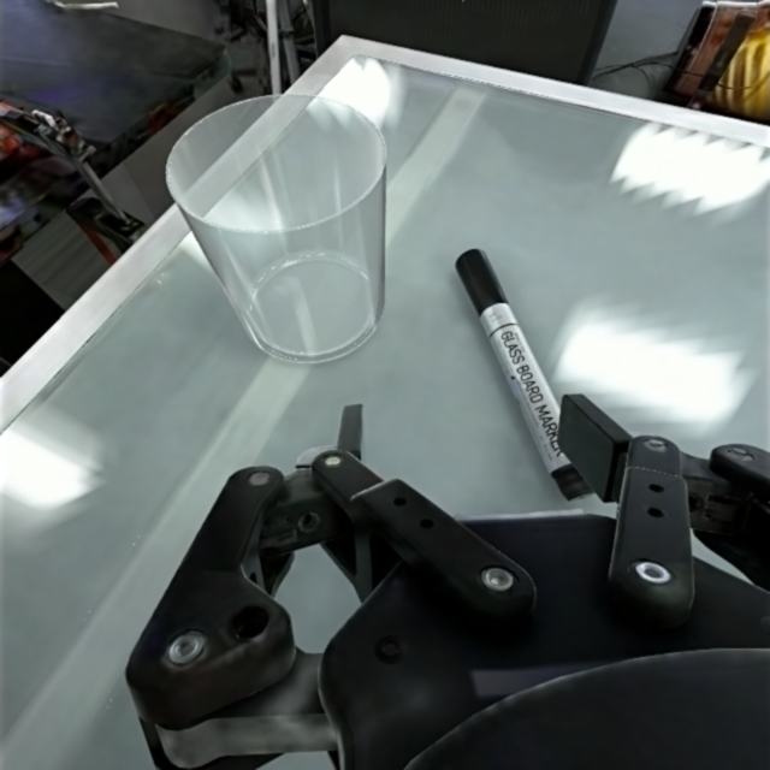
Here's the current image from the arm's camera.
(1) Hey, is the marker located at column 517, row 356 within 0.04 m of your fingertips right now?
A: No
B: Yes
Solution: A
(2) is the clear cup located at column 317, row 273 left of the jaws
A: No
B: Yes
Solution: B
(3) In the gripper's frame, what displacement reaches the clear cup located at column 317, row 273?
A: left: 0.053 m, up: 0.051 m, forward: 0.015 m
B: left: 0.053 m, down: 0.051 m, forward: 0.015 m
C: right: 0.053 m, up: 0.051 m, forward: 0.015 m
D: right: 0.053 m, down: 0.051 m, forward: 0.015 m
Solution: A
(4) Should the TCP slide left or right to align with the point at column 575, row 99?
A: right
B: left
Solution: A
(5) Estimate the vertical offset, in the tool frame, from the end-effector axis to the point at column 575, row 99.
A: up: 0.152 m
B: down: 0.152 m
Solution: A
